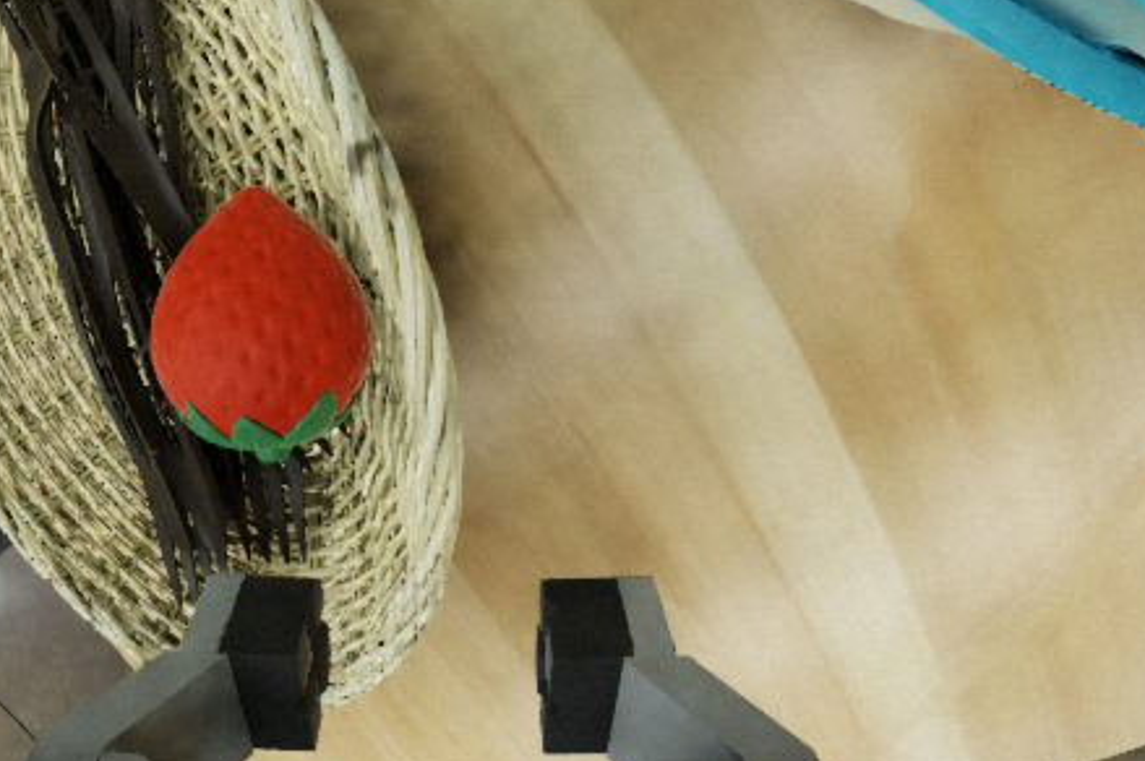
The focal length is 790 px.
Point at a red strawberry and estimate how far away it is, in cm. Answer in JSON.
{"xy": [267, 342], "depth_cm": 13.5}
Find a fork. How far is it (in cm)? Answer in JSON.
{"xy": [142, 449], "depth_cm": 18.1}
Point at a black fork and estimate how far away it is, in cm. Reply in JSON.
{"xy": [92, 212], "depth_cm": 16.4}
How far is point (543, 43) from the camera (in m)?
0.14
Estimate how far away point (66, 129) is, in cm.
16.0
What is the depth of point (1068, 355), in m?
0.13
